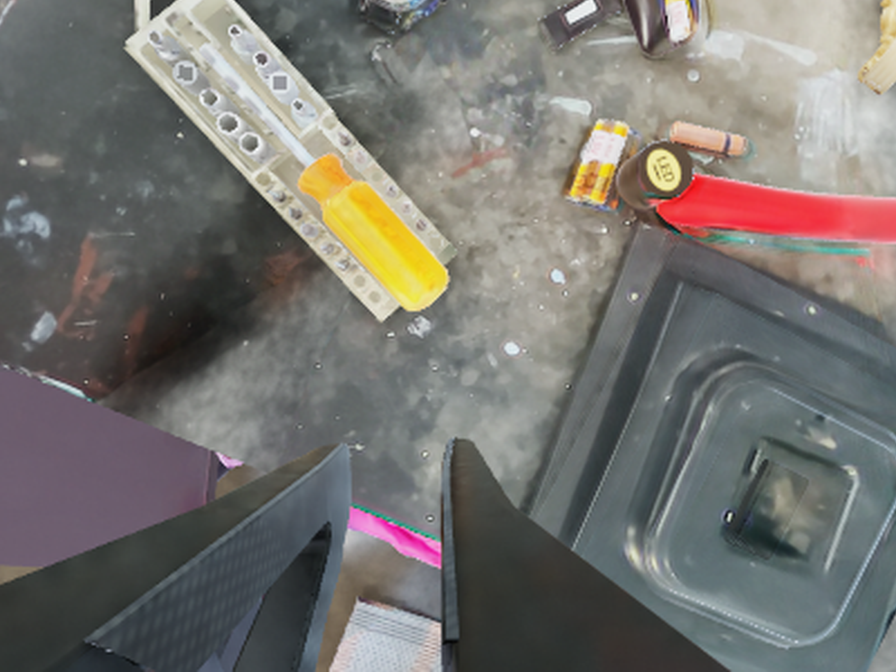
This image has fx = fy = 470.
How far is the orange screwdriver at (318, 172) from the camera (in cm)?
22.9
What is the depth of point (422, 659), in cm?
101.9
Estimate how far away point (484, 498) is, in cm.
5.8
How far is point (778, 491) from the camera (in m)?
0.280
